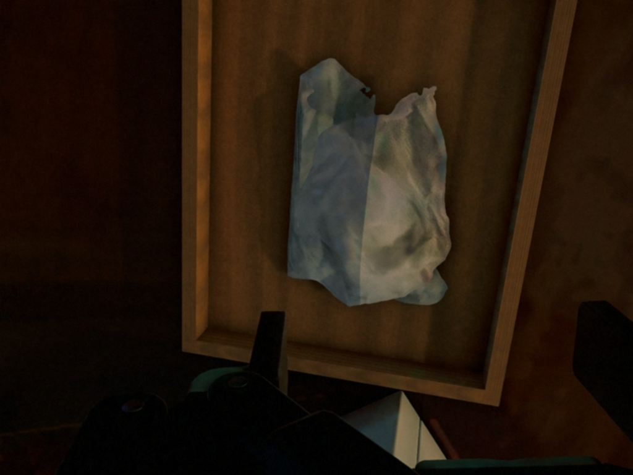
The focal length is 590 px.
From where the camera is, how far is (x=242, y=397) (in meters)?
0.112

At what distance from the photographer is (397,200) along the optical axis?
273mm

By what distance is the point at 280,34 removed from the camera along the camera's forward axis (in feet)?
0.928

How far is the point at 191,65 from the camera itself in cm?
27.9

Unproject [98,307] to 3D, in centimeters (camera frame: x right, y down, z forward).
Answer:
(-13.3, 4.2, 36.1)

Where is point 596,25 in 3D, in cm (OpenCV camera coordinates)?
(12.4, -9.4, 26.2)

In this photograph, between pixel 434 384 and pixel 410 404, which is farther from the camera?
pixel 410 404

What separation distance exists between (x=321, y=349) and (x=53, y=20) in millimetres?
226

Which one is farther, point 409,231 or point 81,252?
point 81,252

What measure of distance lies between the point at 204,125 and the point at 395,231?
108mm

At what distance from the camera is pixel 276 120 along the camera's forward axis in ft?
0.970

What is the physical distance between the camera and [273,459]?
3.80 inches

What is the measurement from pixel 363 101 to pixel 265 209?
0.260 feet

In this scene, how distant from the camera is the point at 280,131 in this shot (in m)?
0.297

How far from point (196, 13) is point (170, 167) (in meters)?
0.087

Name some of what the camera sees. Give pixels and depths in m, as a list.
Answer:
- wooden tray wall [198,141]: 0.290 m
- crumpled cloth [395,226]: 0.280 m

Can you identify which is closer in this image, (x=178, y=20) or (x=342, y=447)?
(x=342, y=447)

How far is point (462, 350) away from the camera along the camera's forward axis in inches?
12.26
